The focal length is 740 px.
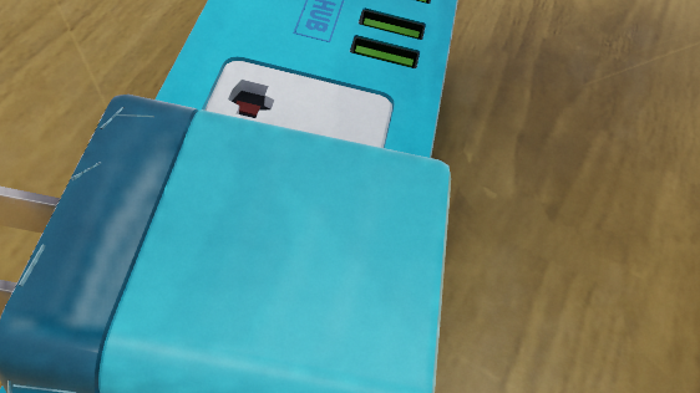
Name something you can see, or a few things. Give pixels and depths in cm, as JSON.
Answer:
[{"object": "small blue charger plug", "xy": [237, 346], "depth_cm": 7.0}]

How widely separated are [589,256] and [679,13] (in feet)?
0.370

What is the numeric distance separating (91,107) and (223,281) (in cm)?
11.0

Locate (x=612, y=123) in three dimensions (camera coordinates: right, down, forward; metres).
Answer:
(0.069, -0.019, 0.194)

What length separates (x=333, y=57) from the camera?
0.479ft

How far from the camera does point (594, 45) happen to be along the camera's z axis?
21.6 centimetres

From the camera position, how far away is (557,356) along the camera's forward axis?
0.143m

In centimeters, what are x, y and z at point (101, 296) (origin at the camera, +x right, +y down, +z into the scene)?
(-2.3, 1.0, 7.1)

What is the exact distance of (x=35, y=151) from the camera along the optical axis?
0.160 metres

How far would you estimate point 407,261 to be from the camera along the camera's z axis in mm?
79

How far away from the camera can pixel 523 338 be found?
0.145 meters

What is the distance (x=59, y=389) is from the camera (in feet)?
0.229

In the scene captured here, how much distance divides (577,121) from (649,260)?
4.5cm

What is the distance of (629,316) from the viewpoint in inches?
5.99
